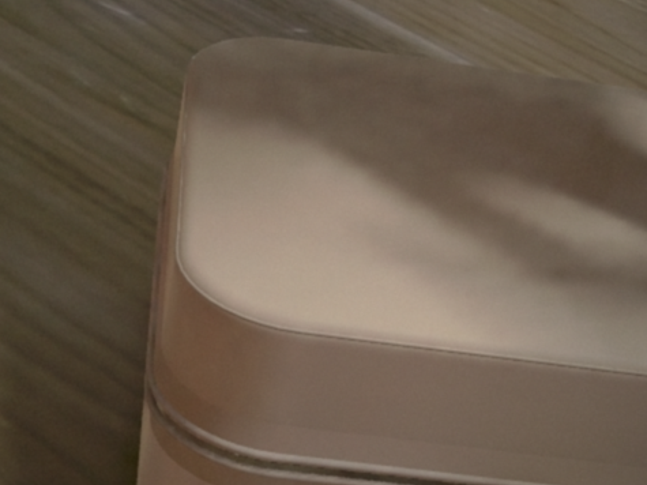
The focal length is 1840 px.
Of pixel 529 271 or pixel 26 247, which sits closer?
pixel 529 271

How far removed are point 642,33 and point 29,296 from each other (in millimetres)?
228

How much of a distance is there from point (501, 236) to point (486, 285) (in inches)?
0.62

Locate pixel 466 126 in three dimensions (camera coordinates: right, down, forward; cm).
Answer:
(2.4, -1.9, 30.6)

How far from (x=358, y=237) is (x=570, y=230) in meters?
0.035

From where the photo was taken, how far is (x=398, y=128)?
301 millimetres

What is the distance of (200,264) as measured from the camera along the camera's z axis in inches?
10.06

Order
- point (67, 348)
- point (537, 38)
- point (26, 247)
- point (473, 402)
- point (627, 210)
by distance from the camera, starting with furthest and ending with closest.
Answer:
point (537, 38) → point (26, 247) → point (67, 348) → point (627, 210) → point (473, 402)

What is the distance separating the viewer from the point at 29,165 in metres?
0.378

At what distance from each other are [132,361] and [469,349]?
9.0 cm

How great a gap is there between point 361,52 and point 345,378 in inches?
3.67

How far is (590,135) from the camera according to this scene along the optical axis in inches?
12.24

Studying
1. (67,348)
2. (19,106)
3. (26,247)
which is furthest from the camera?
(19,106)

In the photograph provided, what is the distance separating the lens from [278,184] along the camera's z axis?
0.276 metres

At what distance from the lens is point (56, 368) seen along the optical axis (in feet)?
1.041

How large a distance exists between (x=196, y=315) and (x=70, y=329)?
0.263ft

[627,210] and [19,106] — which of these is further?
[19,106]

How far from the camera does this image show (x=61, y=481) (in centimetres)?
29.1

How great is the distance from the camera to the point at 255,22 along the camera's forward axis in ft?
1.519

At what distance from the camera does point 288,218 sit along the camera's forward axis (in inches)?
10.53

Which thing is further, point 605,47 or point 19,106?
point 605,47

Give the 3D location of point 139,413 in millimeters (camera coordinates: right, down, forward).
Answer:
(-31, 29, 310)

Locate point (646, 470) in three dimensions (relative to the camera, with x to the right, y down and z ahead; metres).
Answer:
(0.046, 0.032, 0.261)
